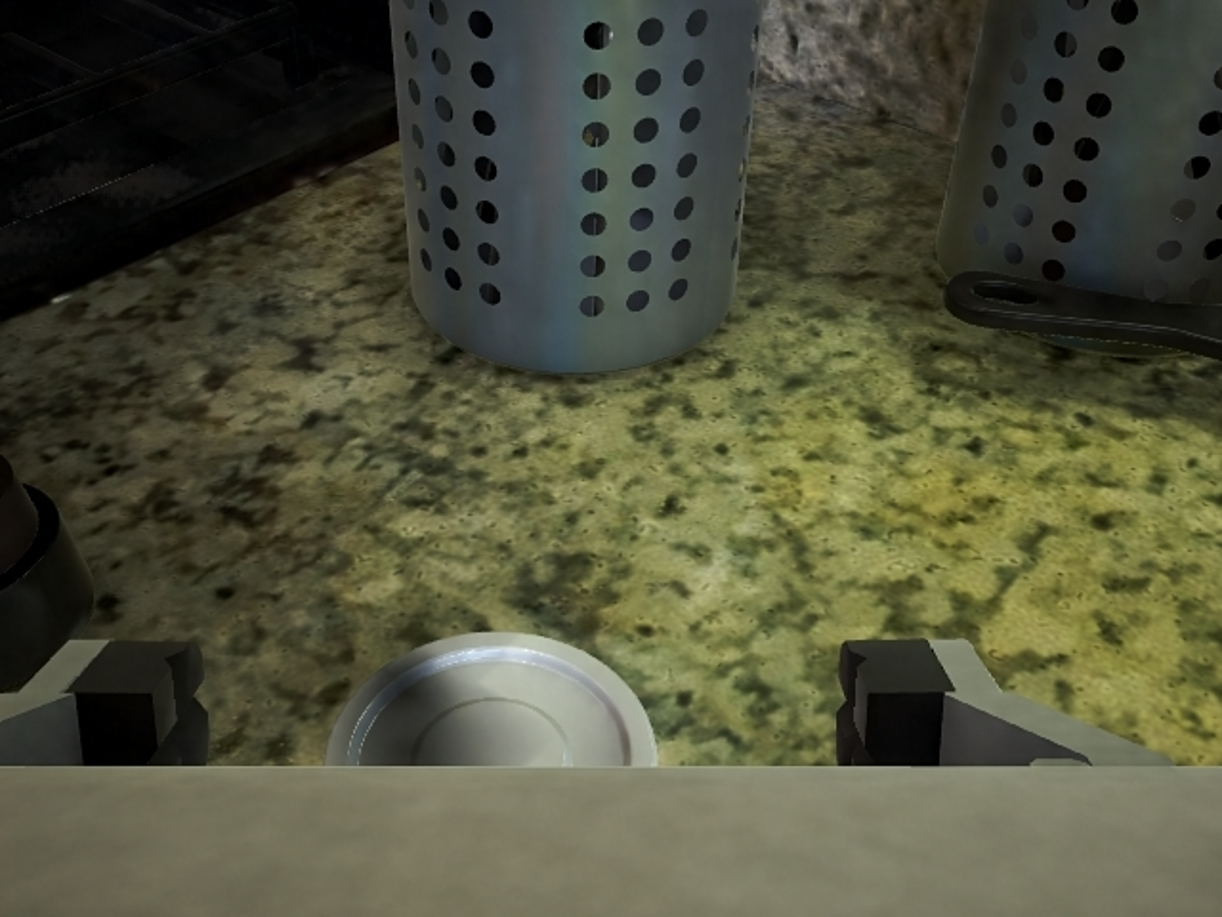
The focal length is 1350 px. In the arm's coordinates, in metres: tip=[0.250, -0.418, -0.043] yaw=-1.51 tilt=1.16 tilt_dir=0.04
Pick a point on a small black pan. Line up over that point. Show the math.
Small black pan: at (1072, 302)
Spot straight below the gripper: (526, 858)
Gap right in the image ≈ 0.166 m
Gap up in the image ≈ 0.263 m
Image right, in the arm's axes = (cos(yaw), sin(yaw)) = (cos(-1.51), sin(-1.51)) = (0.061, -0.998)
Image up, in the arm's axes = (-sin(yaw), cos(yaw)) = (0.998, 0.061)
Move = gap right * image right + gap up * image up = 0.166 * (0.061, -0.998) + 0.263 * (0.998, 0.061) = (0.273, -0.150) m
Goal = tip + move = (0.250, -0.418) + (0.273, -0.150) = (0.523, -0.568) m
Distance to move = sqrt(0.273^2 + (-0.150)^2) = 0.311 m
Lined up to begin with (within 0.02 m)? 0.311 >= 0.02, so no
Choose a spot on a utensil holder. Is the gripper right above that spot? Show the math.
Utensil holder: at (661, 298)
Spot straight below the gripper: (526, 858)
Gap right in the image ≈ 0.032 m
Gap up in the image ≈ 0.264 m
Image right, in the arm's axes = (cos(yaw), sin(yaw)) = (cos(-1.51), sin(-1.51)) = (0.061, -0.998)
Image up, in the arm's axes = (-sin(yaw), cos(yaw)) = (0.998, 0.061)
Move = gap right * image right + gap up * image up = 0.032 * (0.061, -0.998) + 0.264 * (0.998, 0.061) = (0.265, -0.016) m
Goal = tip + move = (0.250, -0.418) + (0.265, -0.016) = (0.515, -0.434) m
Distance to move = sqrt(0.265^2 + (-0.016)^2) = 0.265 m
Lined up (within 0.02 m)? 0.265 >= 0.02, so no
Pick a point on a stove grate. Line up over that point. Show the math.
Stove grate: at (81, 100)
Spot straight below the gripper: (526, 858)
Gap right in the image ≈ -0.182 m
Gap up in the image ≈ 0.365 m
Image right, in the arm's axes = (cos(yaw), sin(yaw)) = (cos(-1.51), sin(-1.51)) = (0.061, -0.998)
Image up, in the arm's axes = (-sin(yaw), cos(yaw)) = (0.998, 0.061)
Move = gap right * image right + gap up * image up = -0.182 * (0.061, -0.998) + 0.365 * (0.998, 0.061) = (0.353, 0.204) m
Goal = tip + move = (0.250, -0.418) + (0.353, 0.204) = (0.603, -0.214) m
Distance to move = sqrt(0.353^2 + 0.204^2) = 0.408 m
Lined up to begin with (within 0.02 m)? 0.408 >= 0.02, so no
